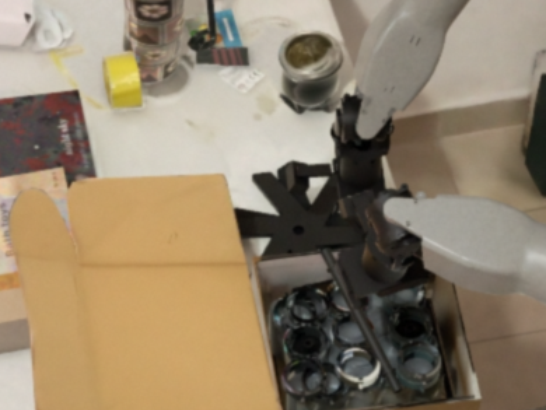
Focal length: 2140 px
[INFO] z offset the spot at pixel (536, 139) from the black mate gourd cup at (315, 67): 0.76 m
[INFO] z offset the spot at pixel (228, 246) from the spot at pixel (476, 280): 0.40 m
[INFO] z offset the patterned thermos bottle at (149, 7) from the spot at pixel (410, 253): 0.56 m
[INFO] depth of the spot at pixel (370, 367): 2.90 m
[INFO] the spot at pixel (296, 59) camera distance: 3.24 m
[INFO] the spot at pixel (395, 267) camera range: 2.61 m
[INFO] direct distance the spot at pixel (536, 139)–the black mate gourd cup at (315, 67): 0.88 m
